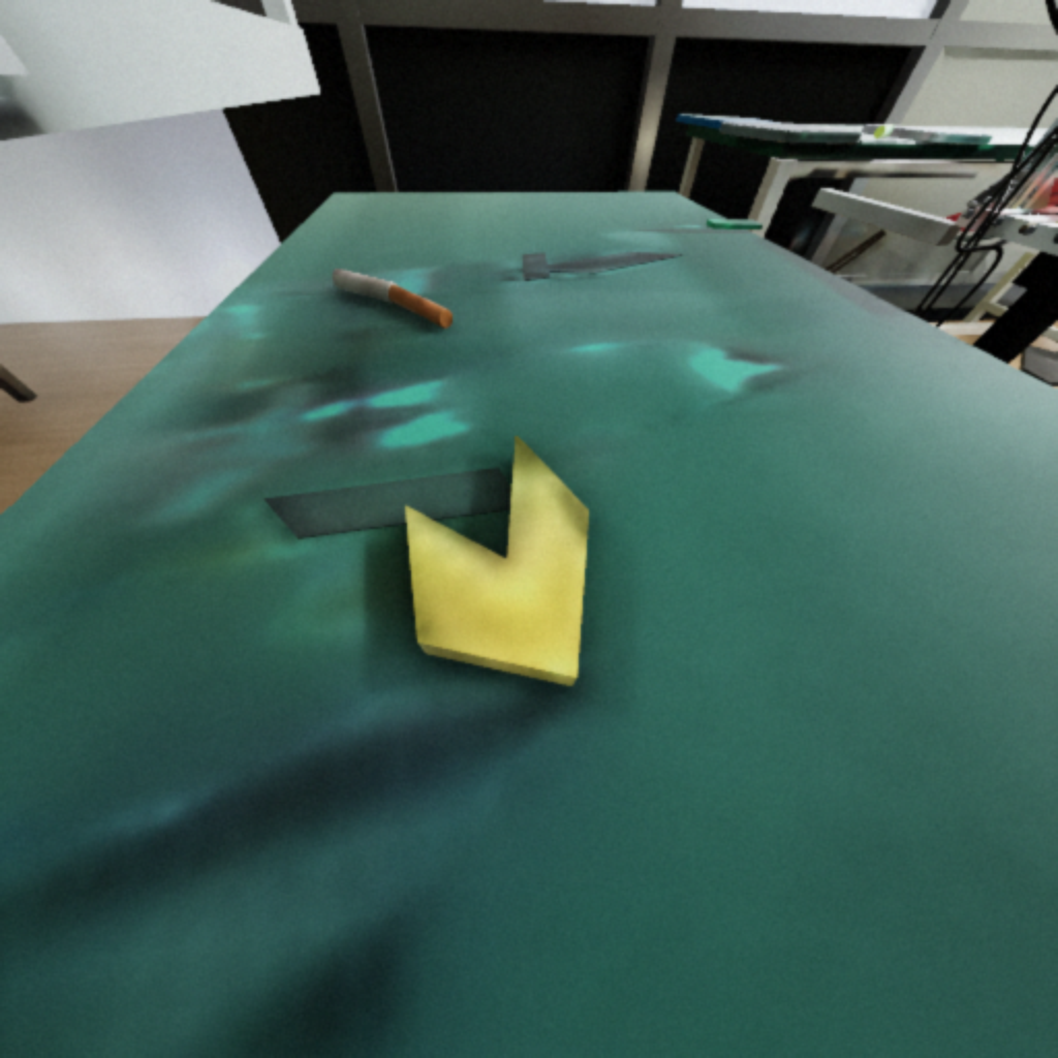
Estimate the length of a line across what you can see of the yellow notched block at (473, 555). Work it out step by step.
Actual span ≈ 5.9 cm
Edges: (409, 551), (584, 564)
Apparent span = √((584 - 409)² + (564 - 551)²) = 175 px
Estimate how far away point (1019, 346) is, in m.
0.528
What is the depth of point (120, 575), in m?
0.125
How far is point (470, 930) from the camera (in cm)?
7.4
